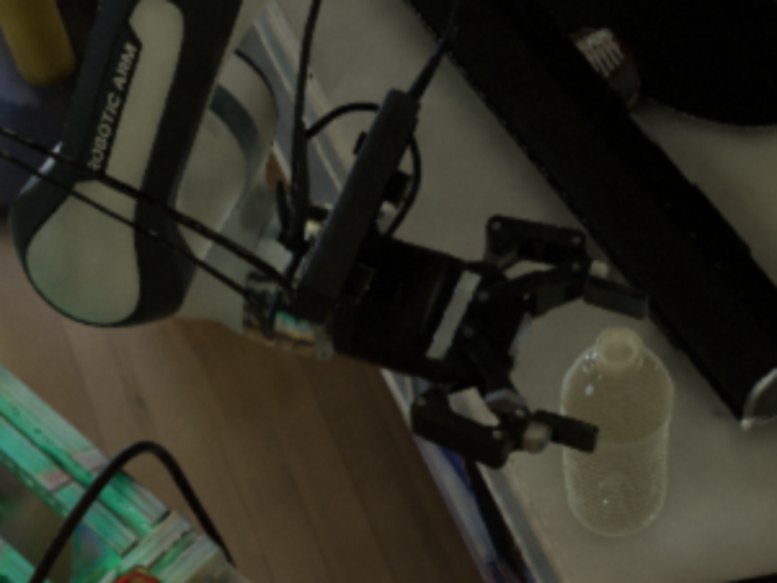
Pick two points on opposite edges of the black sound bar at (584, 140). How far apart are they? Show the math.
Real size ≈ 7.3 cm
Endpoints: (542, 175), (626, 107)
Size in the image = √((626 − 542)² + (175 − 107)²) = 108 px
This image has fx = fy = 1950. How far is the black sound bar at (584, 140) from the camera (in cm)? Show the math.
Distance from the camera = focal length × real size / size in the image = 1950 × 7.3 / 108 = 131.8 cm
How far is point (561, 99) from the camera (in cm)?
130.1
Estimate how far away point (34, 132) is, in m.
2.13
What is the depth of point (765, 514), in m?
1.25
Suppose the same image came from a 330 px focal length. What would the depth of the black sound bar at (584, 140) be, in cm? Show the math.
Distance from the camera = focal length × real size / size in the image = 330 × 7.3 / 108 = 22.3 cm
